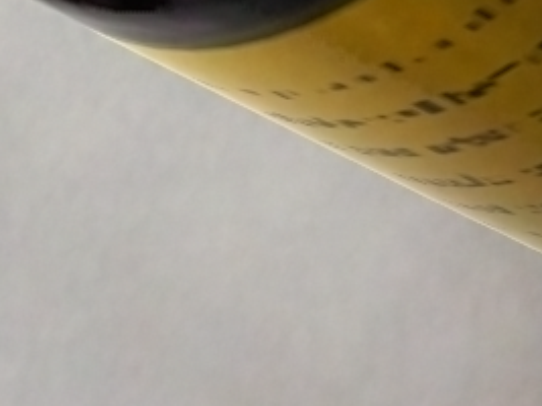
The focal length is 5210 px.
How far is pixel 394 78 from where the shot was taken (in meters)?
0.466

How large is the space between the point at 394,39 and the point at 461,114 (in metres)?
0.017

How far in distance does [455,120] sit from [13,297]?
155mm

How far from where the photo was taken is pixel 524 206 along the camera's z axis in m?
0.495

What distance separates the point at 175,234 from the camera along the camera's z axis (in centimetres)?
60.8

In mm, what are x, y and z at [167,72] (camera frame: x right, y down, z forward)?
(-12, -16, 617)

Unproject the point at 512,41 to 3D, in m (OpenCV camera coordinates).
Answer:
(0.021, -0.014, 0.464)

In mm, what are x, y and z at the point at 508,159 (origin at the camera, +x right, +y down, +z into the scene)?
(22, -4, 483)

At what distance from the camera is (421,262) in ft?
1.914

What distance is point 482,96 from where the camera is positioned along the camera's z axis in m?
0.471

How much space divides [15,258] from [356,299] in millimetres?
54

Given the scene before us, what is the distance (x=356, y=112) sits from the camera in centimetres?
47.4

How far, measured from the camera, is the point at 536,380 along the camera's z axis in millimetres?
568

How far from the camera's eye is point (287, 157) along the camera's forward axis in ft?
1.973

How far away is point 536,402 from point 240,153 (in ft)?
0.189

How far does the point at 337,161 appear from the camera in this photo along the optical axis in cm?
59.6
